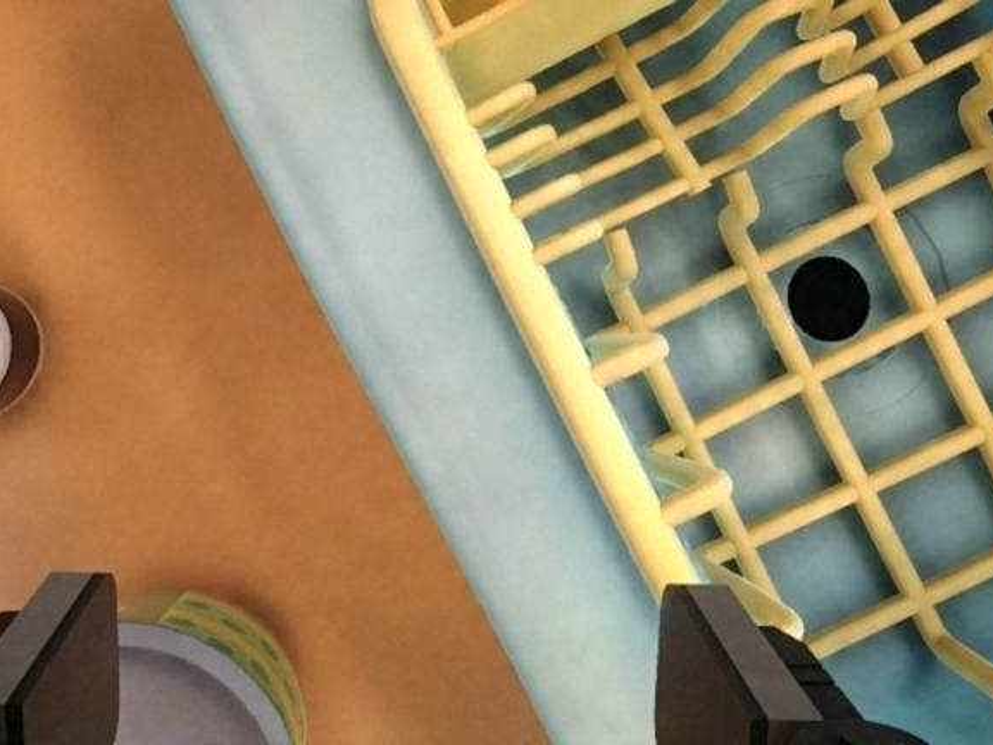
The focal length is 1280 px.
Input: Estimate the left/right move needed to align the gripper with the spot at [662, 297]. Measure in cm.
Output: right: 5.6
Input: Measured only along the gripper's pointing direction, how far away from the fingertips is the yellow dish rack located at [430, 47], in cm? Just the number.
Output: 6.6
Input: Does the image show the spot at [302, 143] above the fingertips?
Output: yes
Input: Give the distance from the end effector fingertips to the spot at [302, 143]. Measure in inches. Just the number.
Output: 3.7
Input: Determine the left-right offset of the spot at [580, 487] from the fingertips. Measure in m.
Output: right: 0.031
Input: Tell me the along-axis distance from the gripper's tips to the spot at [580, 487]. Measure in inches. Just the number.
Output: 2.3
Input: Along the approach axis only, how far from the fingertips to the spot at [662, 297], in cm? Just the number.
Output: 12.0
